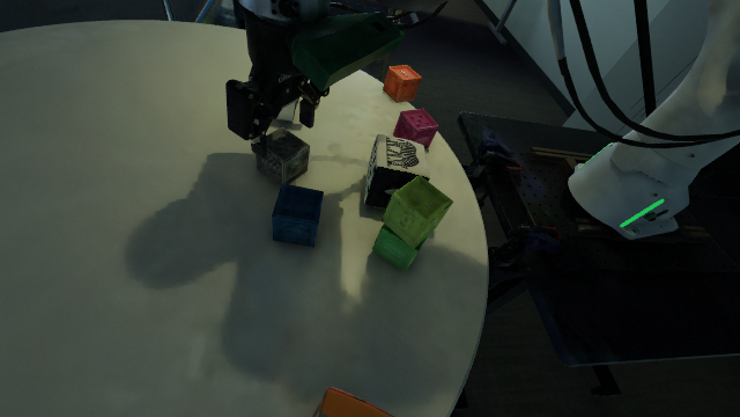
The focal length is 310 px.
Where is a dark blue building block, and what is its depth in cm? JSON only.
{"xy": [301, 212], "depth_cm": 37.8}
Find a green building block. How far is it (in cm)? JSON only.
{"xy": [390, 249], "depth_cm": 40.9}
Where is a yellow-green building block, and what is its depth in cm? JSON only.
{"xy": [405, 212], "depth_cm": 35.7}
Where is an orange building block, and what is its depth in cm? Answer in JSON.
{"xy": [398, 90], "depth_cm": 66.5}
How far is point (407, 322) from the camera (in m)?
0.38
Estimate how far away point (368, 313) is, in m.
0.37
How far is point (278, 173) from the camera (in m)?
0.45
